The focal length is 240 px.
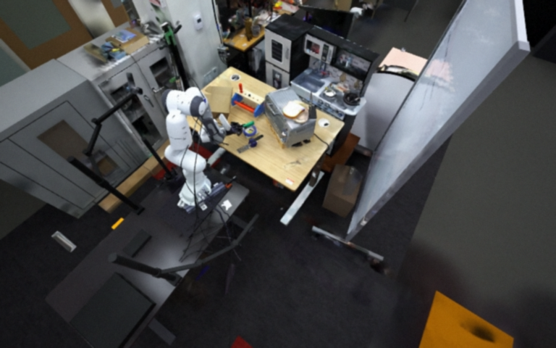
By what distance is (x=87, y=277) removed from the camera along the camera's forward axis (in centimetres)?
145.0

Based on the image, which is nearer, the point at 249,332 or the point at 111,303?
the point at 111,303

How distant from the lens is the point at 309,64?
2.294 m

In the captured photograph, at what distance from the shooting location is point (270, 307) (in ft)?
6.653

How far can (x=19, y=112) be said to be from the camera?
1.679m

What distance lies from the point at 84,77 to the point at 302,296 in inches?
97.30

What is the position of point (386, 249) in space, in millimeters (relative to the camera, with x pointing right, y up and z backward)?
(1027, -706, -2292)

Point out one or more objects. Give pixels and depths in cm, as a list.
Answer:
- silver toaster oven (289, 136): 166.4 cm

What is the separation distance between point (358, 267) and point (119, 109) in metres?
2.555

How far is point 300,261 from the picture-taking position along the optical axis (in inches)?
87.47

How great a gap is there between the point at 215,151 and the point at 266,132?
1122 mm

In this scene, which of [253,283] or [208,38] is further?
[208,38]

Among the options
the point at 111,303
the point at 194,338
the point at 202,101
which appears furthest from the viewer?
the point at 194,338

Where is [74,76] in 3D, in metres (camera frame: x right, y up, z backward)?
(-1.569, 0.752, -1.879)

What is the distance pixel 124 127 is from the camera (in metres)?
2.337

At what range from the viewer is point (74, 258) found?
2200 mm

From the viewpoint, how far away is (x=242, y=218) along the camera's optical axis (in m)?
2.421

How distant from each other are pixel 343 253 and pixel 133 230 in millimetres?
1735
